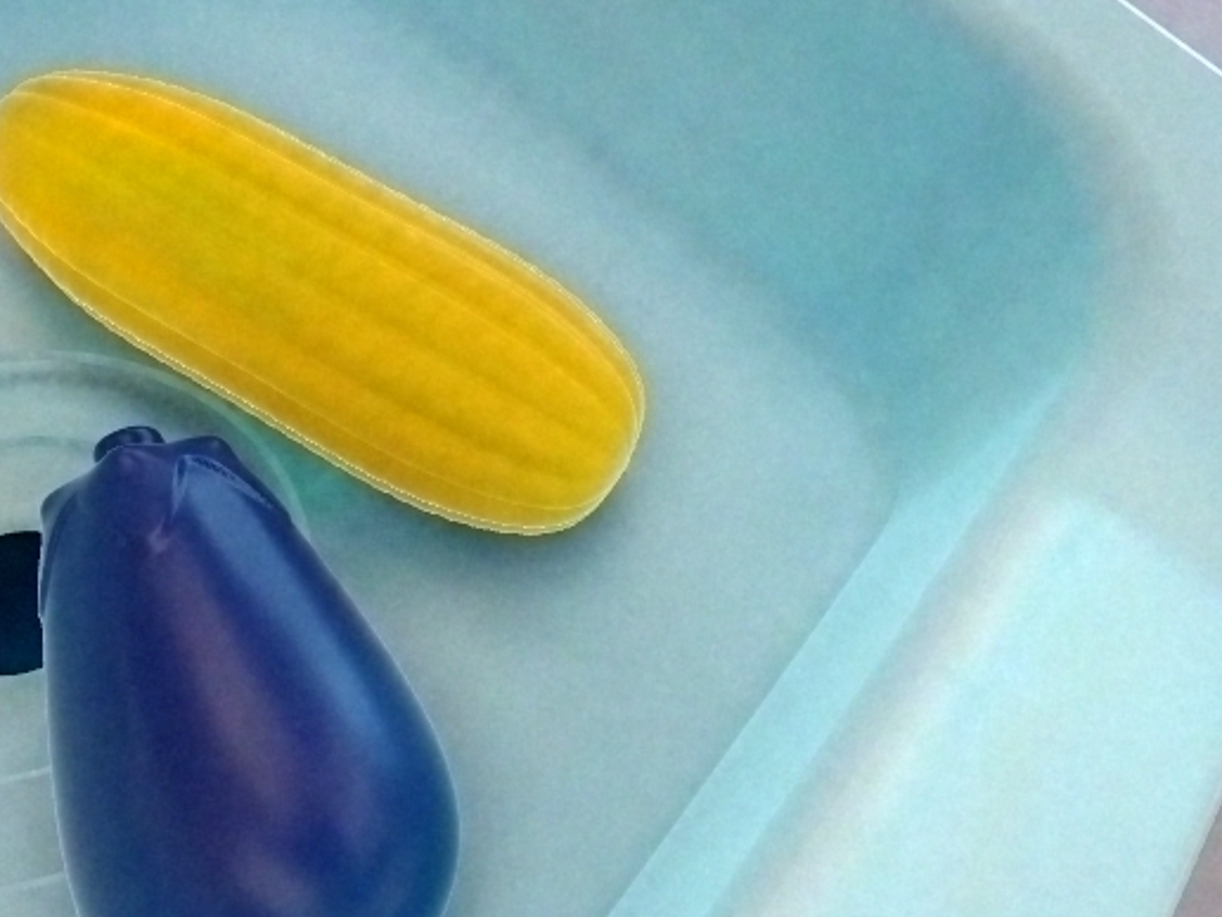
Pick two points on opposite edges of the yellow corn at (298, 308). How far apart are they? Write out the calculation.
Physical size ≈ 3.1 cm
Edge pixels: (243, 409), (369, 178)
Size in pixels = √((369 − 243)² + (409 − 178)²) = 263 px
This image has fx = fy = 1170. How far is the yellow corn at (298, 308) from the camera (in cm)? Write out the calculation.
Depth = focal length × physical size ÷ size in pixels = 1170 × 3.1 ÷ 263 = 13.8 cm
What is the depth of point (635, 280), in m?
0.178
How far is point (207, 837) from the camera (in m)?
0.098
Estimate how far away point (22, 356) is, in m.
0.152
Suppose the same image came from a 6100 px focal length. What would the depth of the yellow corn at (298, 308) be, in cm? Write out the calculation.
Depth = focal length × physical size ÷ size in pixels = 6100 × 3.1 ÷ 263 = 71.9 cm
